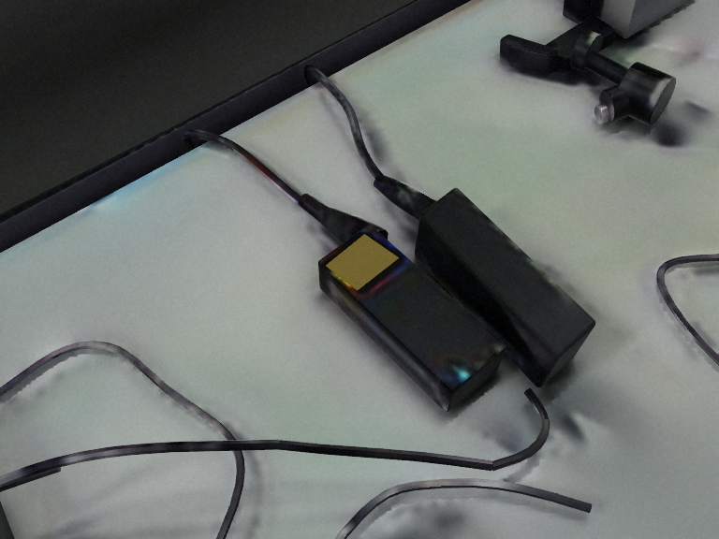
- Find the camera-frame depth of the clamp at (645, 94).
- 466 millimeters.
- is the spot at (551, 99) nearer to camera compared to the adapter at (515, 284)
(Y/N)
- N.
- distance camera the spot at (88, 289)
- 468 millimeters.
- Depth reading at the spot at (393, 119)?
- 515 millimeters.
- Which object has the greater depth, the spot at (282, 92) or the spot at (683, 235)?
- The spot at (282, 92).
